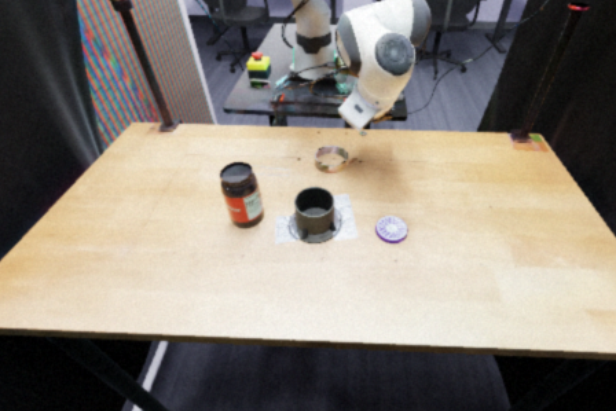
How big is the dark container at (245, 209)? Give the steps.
Actual size ≈ 13.8 cm
Edges: (233, 162), (250, 228)
Size in pixels = sqrt((250 - 233)^2 + (228 - 162)^2) = 68 px
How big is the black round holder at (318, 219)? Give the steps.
Actual size ≈ 11.4 cm
Edges: (312, 186), (317, 243)
Size in pixels = sqrt((317 - 312)^2 + (243 - 186)^2) = 57 px
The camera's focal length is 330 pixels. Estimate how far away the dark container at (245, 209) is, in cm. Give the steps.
Depth = focal length * actual size / size in pixels = 330 * 13.8 / 68 = 67.0 cm
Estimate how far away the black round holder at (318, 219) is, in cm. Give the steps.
Depth = focal length * actual size / size in pixels = 330 * 11.4 / 57 = 66.0 cm
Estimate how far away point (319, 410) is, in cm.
115.5
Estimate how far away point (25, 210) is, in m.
0.687
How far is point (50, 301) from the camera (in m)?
0.561
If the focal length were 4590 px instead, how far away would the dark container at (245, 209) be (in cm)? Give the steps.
Depth = focal length * actual size / size in pixels = 4590 * 13.8 / 68 = 931.5 cm
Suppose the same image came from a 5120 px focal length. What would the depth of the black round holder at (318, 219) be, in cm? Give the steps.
Depth = focal length * actual size / size in pixels = 5120 * 11.4 / 57 = 1024.0 cm
